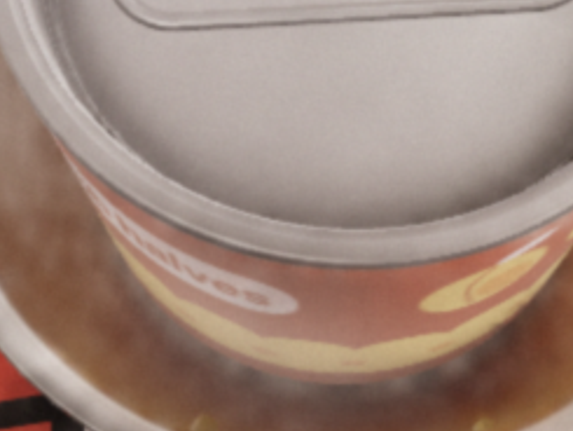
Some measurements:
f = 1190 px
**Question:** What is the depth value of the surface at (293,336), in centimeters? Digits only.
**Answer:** 12.2

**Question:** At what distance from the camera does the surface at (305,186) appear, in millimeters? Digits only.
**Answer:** 105

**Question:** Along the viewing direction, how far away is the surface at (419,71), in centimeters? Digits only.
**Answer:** 10.8

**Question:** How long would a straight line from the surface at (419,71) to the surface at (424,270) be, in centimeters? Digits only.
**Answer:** 2.0

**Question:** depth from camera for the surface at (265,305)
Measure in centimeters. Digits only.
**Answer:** 11.2

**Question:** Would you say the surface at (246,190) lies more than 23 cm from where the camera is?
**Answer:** No

